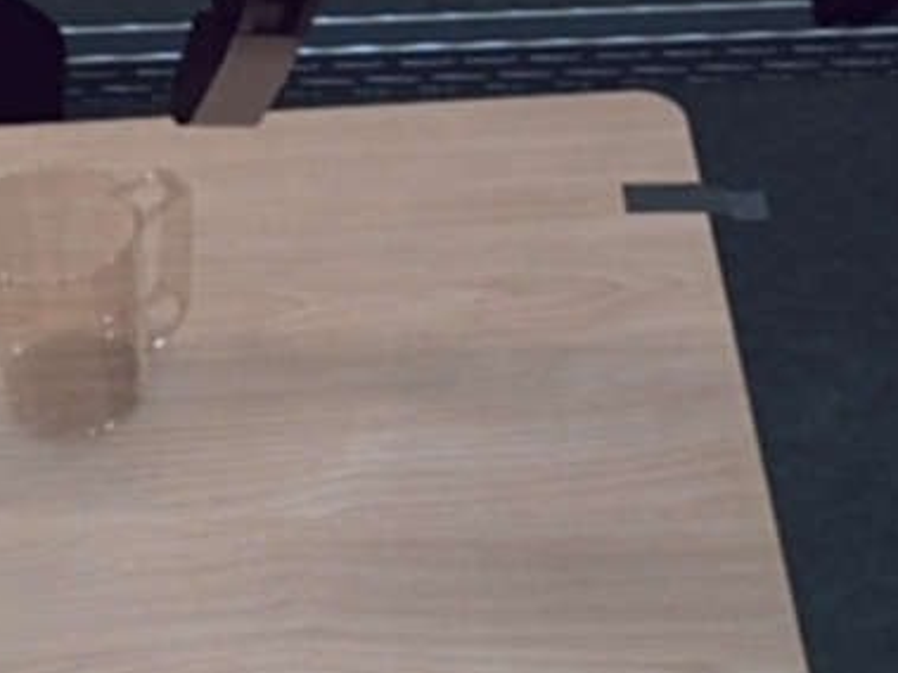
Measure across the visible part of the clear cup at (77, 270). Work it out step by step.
Real size ≈ 12.2 cm
Endpoints: (77, 163), (77, 440)
Apparent size = 440 - 163 = 277 px
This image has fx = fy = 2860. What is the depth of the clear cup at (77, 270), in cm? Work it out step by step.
Depth = focal length · real size / apparent size = 2860 · 12.2 / 277 = 126.0 cm
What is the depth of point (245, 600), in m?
1.185
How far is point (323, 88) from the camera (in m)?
2.414
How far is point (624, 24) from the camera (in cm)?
238.7
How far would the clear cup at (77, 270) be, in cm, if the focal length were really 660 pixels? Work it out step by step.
Depth = focal length · real size / apparent size = 660 · 12.2 / 277 = 29.1 cm
